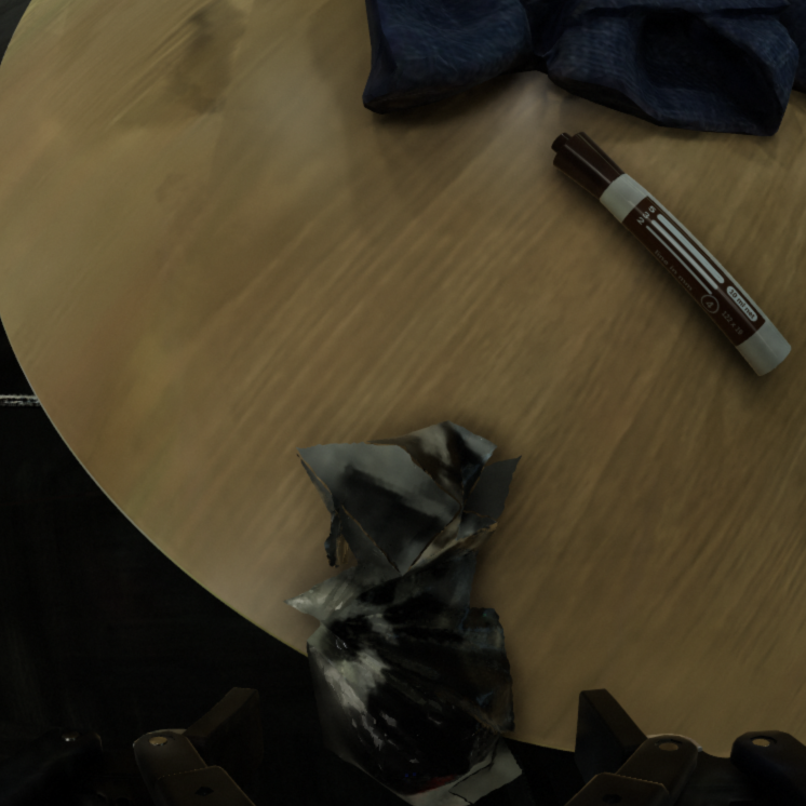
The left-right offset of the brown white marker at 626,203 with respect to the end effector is 7.5cm right.
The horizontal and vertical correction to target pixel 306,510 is 4.0cm left and 5.7cm up.
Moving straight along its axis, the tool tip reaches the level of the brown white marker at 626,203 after 2.2cm.
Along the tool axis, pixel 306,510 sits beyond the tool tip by 3.8cm.
